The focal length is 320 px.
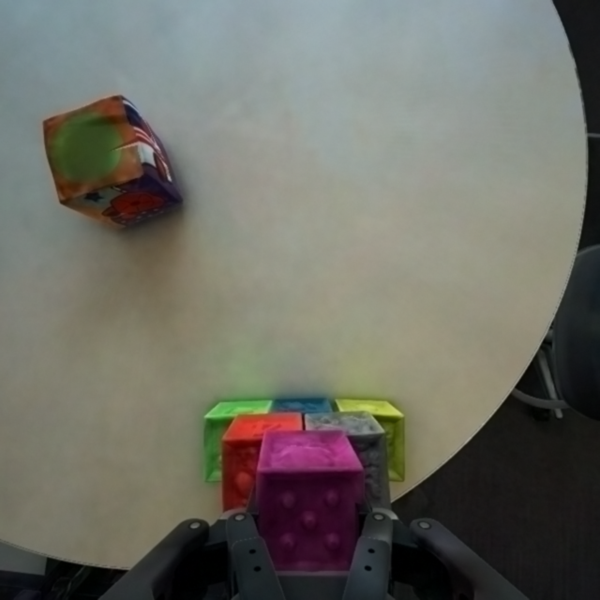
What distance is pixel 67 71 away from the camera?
1.172 ft

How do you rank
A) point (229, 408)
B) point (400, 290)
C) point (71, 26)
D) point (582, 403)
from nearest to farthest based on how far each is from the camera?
point (229, 408)
point (400, 290)
point (71, 26)
point (582, 403)

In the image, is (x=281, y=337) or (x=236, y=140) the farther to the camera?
(x=236, y=140)

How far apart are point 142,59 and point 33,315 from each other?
307 mm

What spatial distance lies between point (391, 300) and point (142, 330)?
0.261m

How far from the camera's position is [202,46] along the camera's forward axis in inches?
14.15

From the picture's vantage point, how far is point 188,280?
1.092ft

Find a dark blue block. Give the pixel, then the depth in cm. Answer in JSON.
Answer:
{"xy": [303, 408], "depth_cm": 28.8}

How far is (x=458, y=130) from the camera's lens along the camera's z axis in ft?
1.142

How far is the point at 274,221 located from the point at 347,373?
177mm

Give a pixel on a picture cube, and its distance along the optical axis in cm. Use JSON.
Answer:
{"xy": [91, 138], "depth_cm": 26.4}

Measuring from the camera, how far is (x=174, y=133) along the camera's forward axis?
349 millimetres

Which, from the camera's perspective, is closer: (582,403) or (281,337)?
(281,337)

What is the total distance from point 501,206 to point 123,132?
0.374m

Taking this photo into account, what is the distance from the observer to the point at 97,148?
0.263 m

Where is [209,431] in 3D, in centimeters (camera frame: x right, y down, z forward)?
(-7.6, 11.1, 26.7)

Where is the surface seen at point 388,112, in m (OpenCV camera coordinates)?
(0.098, -0.208, 0.351)

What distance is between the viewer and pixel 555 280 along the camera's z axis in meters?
0.331

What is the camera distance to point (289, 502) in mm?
155
